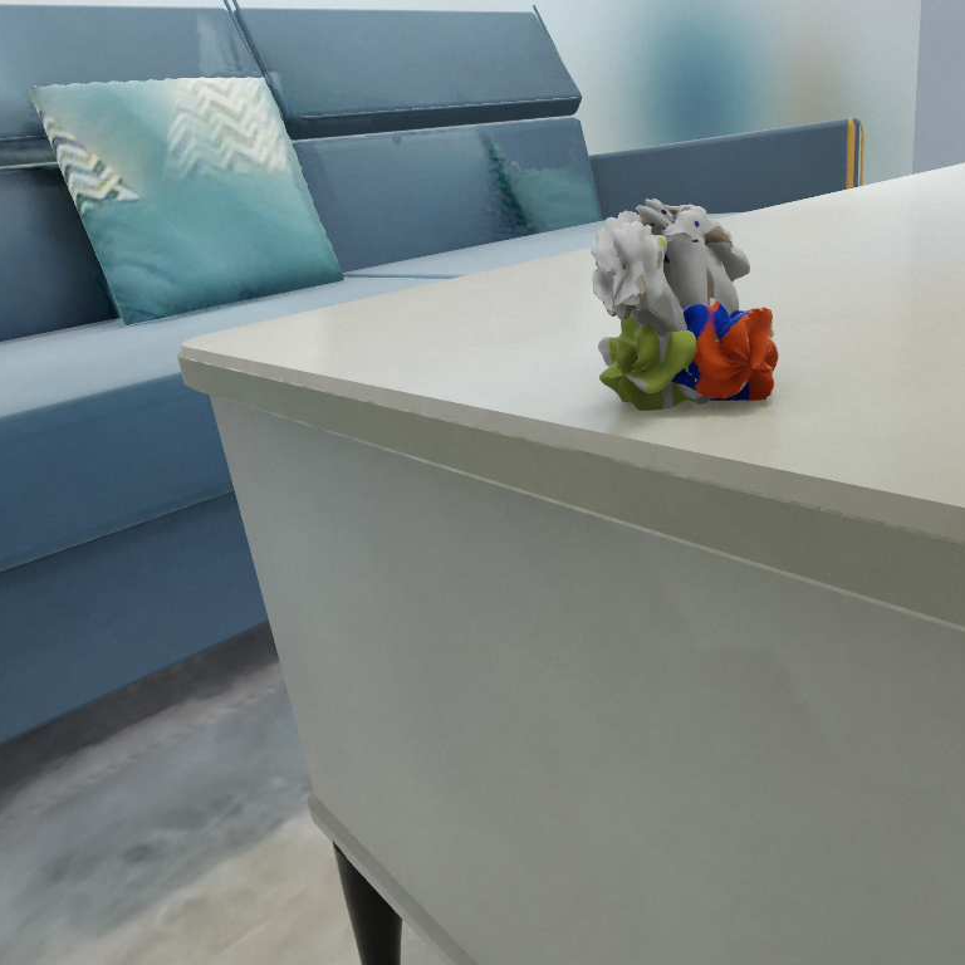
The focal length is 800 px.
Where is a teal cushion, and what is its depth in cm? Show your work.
Position in the image: (236, 195)
Edges: (146, 80), (232, 302)
Apparent size = √((232 - 146)² + (302 - 80)²) = 238 px
Real size ≈ 37.0 cm
Distance from the camera = focal length · real size / apparent size = 800 · 37.0 / 238 = 124.4 cm
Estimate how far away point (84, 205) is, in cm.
120.3
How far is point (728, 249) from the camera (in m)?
0.20
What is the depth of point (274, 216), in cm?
133.8
